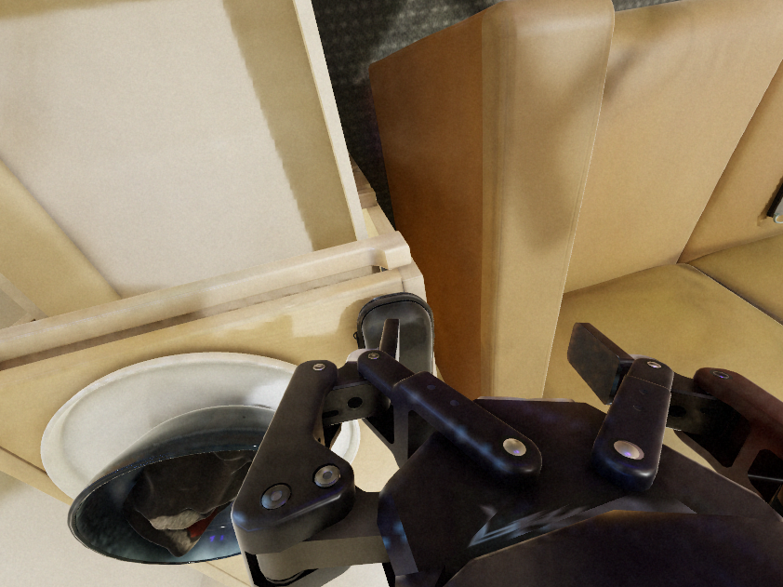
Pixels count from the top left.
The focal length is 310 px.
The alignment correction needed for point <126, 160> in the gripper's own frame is 333 millimeters to the left and 95 millimeters up.
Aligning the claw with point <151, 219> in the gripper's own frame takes 337 millimeters to the left and 36 millimeters up.
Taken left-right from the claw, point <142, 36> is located 279 millimeters to the left.
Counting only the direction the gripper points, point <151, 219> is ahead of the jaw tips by 199 millimeters.
